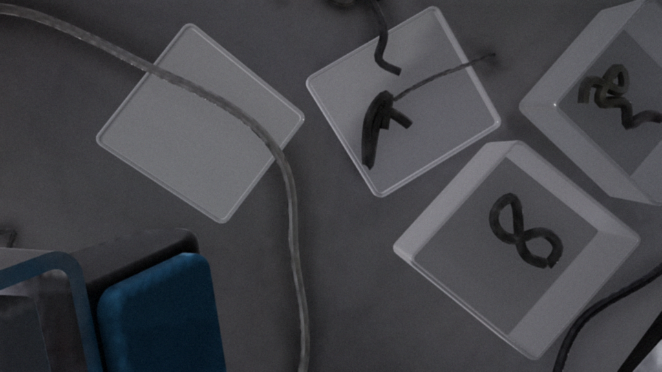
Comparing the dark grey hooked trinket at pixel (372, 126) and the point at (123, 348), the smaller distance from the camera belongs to the point at (123, 348).
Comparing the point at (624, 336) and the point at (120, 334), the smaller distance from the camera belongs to the point at (120, 334).
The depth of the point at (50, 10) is 21.8 cm.
